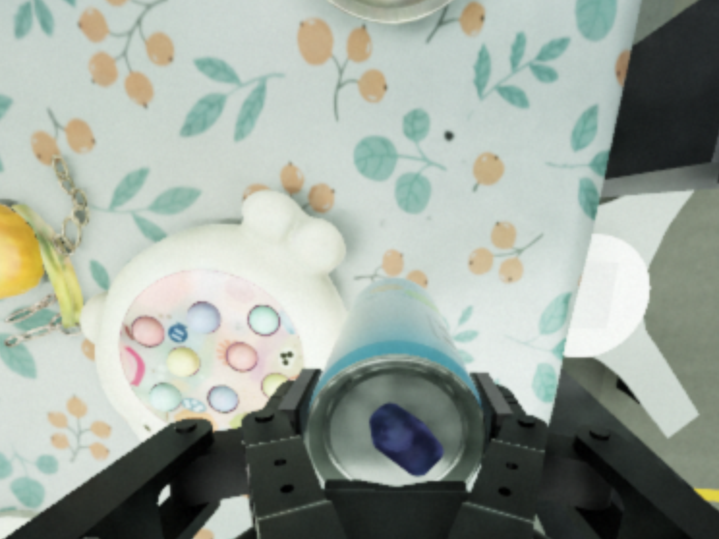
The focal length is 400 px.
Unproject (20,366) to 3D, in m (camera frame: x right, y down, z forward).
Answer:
(-0.297, 0.092, 0.390)

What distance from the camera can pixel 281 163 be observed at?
0.346m

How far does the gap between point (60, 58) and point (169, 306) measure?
194 mm

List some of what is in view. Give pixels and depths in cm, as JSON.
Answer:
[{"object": "orange yellow toy", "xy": [2, 252], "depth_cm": 34.2}]

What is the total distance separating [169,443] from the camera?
0.098 metres

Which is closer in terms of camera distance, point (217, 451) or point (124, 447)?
point (217, 451)

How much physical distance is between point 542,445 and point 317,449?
0.065 m

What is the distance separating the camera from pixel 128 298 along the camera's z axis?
0.321m

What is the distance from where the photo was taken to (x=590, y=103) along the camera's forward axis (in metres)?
0.314

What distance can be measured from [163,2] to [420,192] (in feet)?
0.727

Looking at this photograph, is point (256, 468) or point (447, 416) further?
point (447, 416)

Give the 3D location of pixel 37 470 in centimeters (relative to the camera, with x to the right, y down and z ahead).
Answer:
(-30.7, 19.9, 40.4)

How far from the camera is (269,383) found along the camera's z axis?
31.4 centimetres

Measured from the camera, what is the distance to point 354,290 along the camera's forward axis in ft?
1.159

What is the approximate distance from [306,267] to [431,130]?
0.144 m

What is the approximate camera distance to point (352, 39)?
330 millimetres

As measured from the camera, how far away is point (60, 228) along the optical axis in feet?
1.211

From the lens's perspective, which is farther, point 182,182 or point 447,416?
point 182,182
